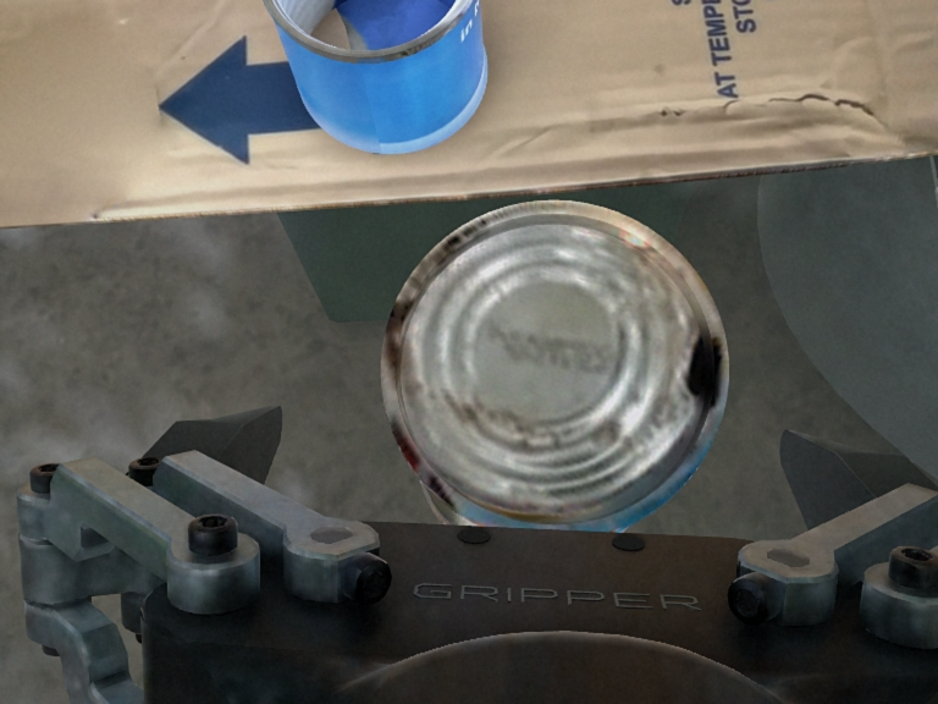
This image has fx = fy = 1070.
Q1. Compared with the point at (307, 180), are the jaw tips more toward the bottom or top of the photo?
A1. bottom

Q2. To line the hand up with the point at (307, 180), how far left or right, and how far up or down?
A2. 7.3 cm left; 3.8 cm up

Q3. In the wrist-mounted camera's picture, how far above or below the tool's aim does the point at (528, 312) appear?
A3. 1.8 cm up

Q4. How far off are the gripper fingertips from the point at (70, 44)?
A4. ~24.9 cm

